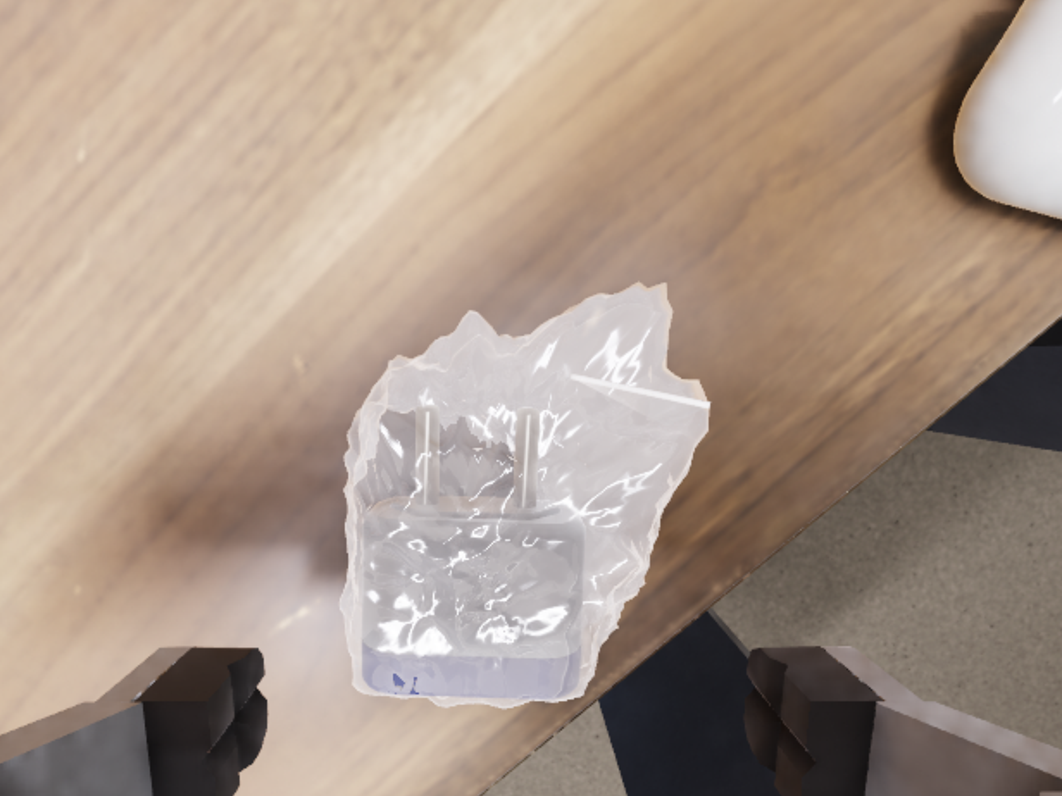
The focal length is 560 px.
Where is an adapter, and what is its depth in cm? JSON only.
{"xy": [538, 567], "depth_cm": 9.9}
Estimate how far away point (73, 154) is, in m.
0.111
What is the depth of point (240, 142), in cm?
11.0
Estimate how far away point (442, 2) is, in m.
0.106
